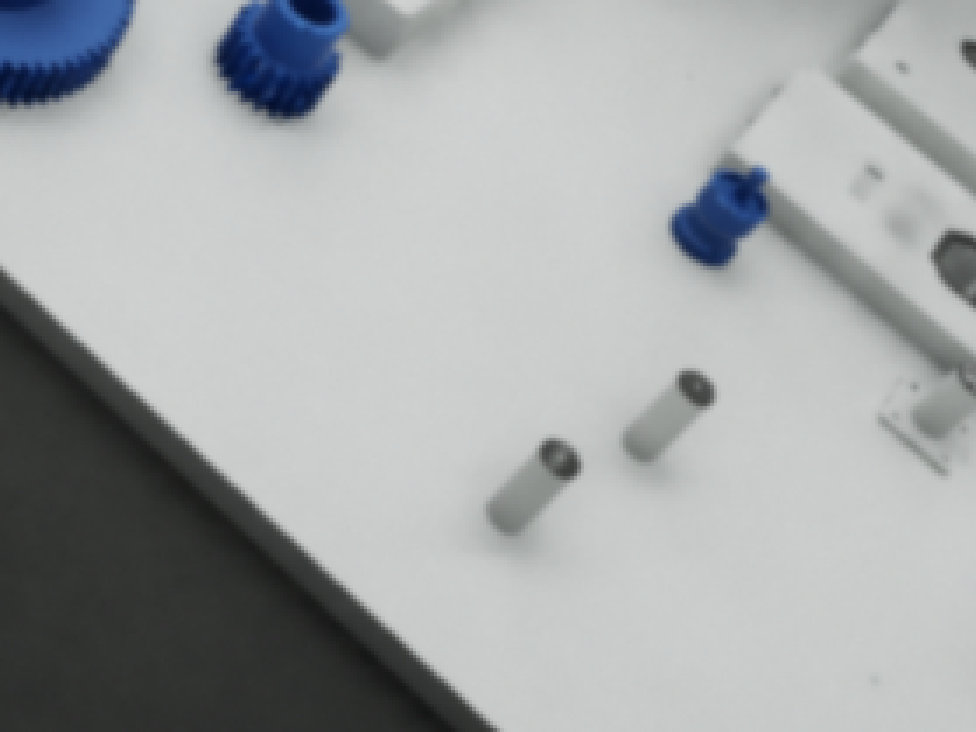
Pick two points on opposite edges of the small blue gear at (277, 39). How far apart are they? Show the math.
Physical size ≈ 2.2 cm
Edge pixels: (238, 13), (335, 78)
Apparent size = √((335 − 238)² + (78 − 13)²) = 117 px
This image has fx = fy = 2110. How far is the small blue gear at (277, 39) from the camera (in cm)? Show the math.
Depth = focal length × physical size / apparent size = 2110 × 2.2 / 117 = 39.7 cm
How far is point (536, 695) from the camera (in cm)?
33.9
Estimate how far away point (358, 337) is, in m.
0.376
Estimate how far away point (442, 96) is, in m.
0.434
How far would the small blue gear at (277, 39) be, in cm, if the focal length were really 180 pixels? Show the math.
Depth = focal length × physical size / apparent size = 180 × 2.2 / 117 = 3.4 cm
